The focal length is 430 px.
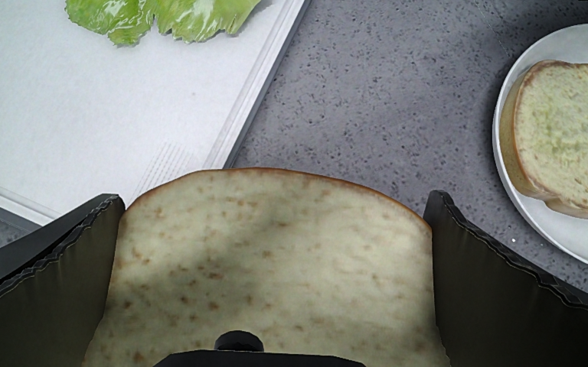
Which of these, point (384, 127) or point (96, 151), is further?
point (384, 127)

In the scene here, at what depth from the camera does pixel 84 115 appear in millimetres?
283

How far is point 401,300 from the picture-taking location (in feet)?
0.39

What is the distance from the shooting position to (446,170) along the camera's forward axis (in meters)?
0.30

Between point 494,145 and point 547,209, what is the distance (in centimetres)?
5.8

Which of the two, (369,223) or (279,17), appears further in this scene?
(279,17)

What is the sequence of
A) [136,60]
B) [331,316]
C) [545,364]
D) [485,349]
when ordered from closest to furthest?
1. [545,364]
2. [485,349]
3. [331,316]
4. [136,60]

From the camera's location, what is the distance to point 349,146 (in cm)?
30.1

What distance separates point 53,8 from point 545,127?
347mm

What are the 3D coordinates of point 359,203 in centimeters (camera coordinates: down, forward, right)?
(0.6, 12.4, 1.9)

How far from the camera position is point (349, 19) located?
32.2 cm

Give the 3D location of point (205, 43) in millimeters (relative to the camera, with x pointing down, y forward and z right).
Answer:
(-98, 300, -62)

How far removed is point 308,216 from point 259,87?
191mm

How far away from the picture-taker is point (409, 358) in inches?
4.58

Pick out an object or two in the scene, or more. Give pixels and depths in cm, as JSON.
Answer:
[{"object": "white plate", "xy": [560, 228], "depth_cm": 29.5}]

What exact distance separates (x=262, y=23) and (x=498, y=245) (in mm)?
257

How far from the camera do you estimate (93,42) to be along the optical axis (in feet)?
0.96

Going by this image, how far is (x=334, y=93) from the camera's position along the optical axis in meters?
0.31
